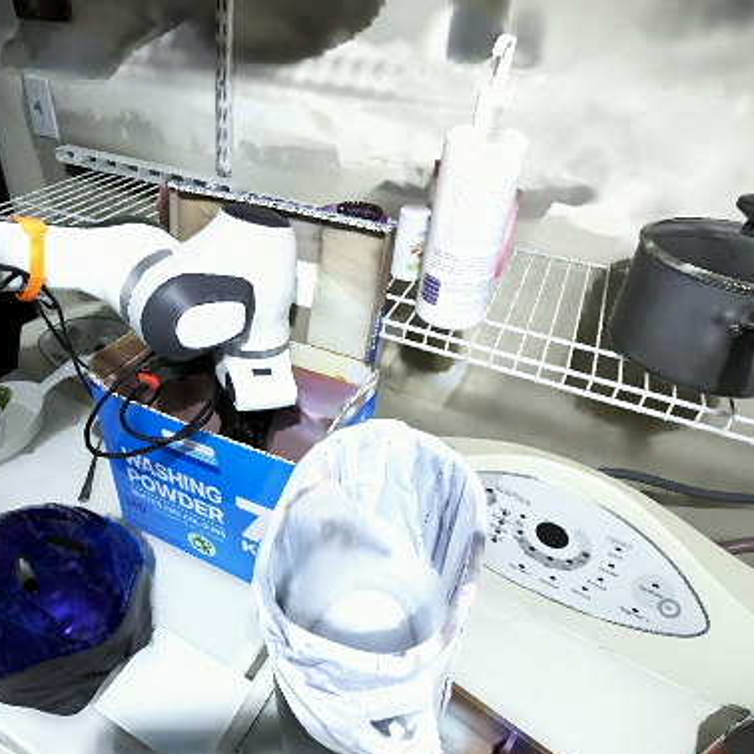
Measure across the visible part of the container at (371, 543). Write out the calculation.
Physical span ≈ 28.3 cm
Opposite edges: (329, 747), (398, 420)
Span in the image = √((398 − 329)² + (747 − 420)²) = 334 px
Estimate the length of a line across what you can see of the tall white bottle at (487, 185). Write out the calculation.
Physical span ≈ 7.9 cm
Opposite edges: (439, 173), (516, 192)
Span in the image = √((516 − 439)² + (192 − 173)²) = 79 px
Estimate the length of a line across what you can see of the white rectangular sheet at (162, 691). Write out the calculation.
Physical span ≈ 13.4 cm
Opposite edges: (123, 668), (225, 730)
Span in the image = √((225 − 123)² + (730 − 668)²) = 119 px
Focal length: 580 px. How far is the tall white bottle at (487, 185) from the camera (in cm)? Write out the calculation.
Distance from the camera = focal length × physical span ÷ span in the image = 580 × 7.9 ÷ 79 = 58.0 cm
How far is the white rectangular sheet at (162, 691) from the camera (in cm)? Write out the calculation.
Distance from the camera = focal length × physical span ÷ span in the image = 580 × 13.4 ÷ 119 = 65.3 cm
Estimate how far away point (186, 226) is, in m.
0.705
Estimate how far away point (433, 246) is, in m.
0.624
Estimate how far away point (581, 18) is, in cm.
70.6
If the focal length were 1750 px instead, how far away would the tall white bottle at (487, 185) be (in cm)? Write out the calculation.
Distance from the camera = focal length × physical span ÷ span in the image = 1750 × 7.9 ÷ 79 = 175.0 cm
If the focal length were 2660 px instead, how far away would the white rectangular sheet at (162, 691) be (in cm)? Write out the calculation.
Distance from the camera = focal length × physical span ÷ span in the image = 2660 × 13.4 ÷ 119 = 299.5 cm
